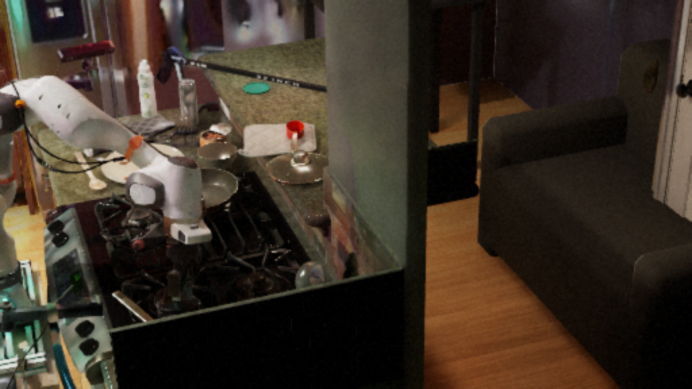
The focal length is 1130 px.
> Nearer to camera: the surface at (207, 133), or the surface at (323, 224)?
the surface at (323, 224)
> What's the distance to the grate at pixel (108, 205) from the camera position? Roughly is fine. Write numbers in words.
three hundred twenty-four centimetres
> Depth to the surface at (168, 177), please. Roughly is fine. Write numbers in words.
two hundred fifty-five centimetres
